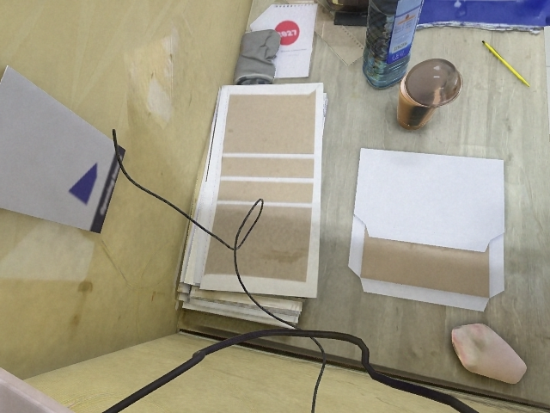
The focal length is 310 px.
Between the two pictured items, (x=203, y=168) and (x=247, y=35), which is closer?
(x=203, y=168)

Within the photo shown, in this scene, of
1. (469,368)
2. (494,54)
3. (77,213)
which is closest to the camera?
(77,213)

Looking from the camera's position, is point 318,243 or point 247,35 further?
point 247,35

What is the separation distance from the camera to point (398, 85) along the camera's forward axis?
0.651m

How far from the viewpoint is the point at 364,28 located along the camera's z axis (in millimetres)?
701

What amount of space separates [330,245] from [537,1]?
680mm

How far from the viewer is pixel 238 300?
53.6 cm

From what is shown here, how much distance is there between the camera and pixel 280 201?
1.840 ft

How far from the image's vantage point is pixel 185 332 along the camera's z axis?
0.608m

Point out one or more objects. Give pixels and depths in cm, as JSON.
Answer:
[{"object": "clear domed cup lid", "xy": [427, 77], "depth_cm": 48.8}, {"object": "black cable", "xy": [155, 385], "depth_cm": 17.3}, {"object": "black base plate", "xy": [351, 16], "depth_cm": 71.1}]

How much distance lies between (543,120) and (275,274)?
1.923ft

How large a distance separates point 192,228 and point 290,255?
191 millimetres

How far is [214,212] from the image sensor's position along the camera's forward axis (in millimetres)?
573

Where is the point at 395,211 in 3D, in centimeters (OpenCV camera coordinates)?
(22.6, 0.9, 57.6)

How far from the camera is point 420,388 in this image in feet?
0.521

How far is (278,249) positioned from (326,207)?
0.137m

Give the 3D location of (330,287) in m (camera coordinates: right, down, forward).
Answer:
(0.101, 0.148, 0.562)

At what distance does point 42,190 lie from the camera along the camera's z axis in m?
0.278
